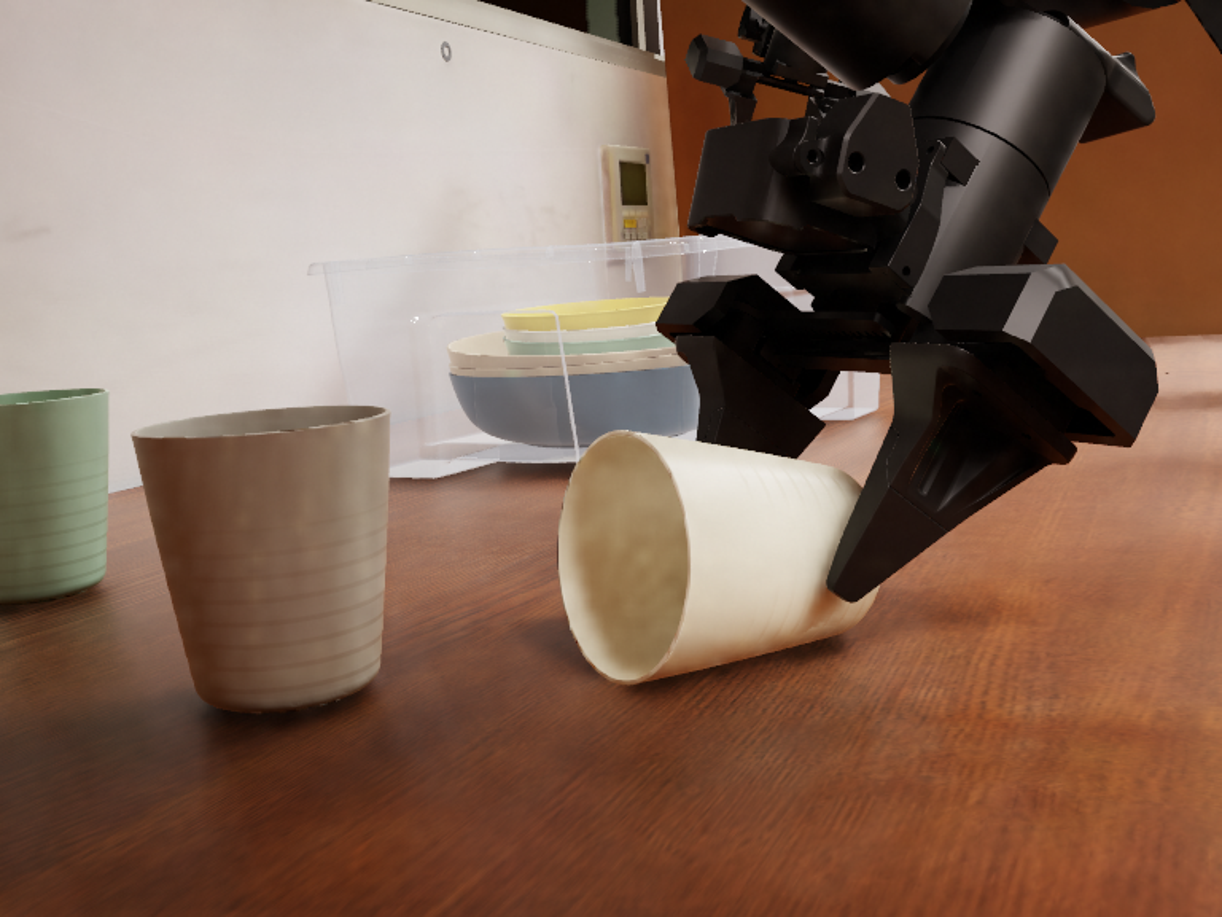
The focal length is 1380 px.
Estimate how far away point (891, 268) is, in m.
0.419
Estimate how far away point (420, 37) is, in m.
1.236
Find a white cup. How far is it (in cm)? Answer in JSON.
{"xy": [713, 593], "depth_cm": 38.8}
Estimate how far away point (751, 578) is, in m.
0.396
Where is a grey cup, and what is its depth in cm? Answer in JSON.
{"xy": [250, 577], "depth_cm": 38.8}
